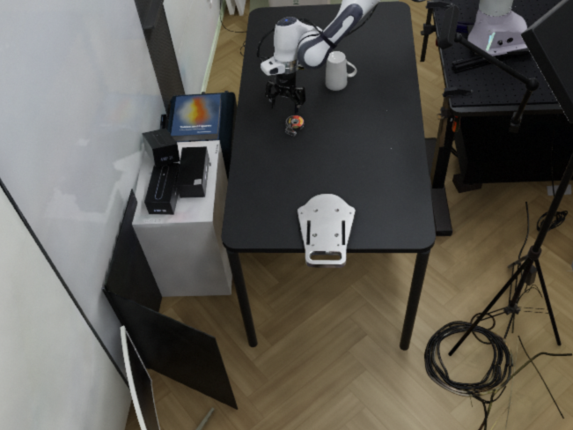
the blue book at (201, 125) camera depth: 2.82 m.
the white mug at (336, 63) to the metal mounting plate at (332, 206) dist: 0.61 m.
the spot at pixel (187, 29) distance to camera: 3.35 m.
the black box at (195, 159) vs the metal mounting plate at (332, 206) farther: The black box.
